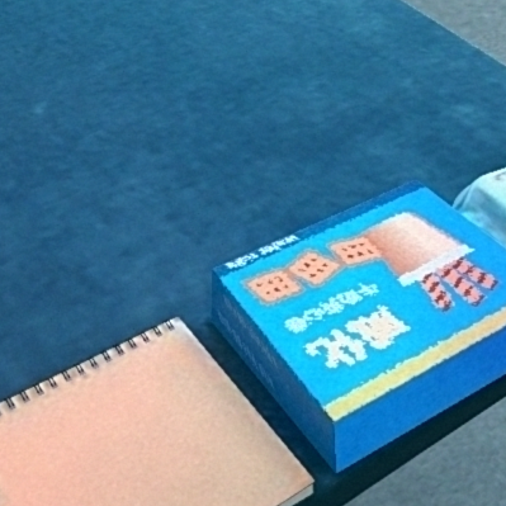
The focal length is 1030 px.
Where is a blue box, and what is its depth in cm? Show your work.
Position in the image: (403, 350)
Edge pixels: (260, 379), (495, 241)
Apparent size = √((495 - 260)² + (379 - 241)²) = 273 px
True size ≈ 17.0 cm
Distance from the camera = focal length · true size / apparent size = 1030 · 17.0 / 273 = 64.1 cm
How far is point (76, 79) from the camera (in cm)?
87.2
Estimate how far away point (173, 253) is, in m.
0.709
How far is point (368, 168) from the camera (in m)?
0.788
